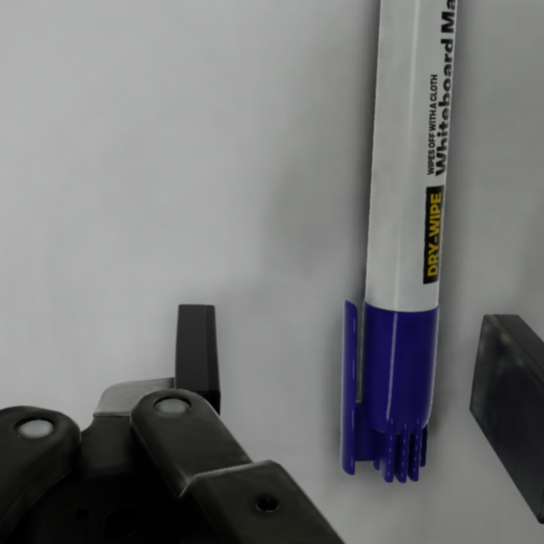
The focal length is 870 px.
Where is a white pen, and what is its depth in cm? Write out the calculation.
Location: (424, 135)
Endpoints: (375, 105), (450, 108)
Apparent size = √((450 - 375)² + (108 - 105)²) = 75 px
True size ≈ 1.5 cm
Depth = focal length × true size / apparent size = 870 × 1.5 / 75 = 17.4 cm
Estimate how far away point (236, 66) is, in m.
0.183
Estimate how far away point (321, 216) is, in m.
0.189
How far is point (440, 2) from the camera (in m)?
0.165
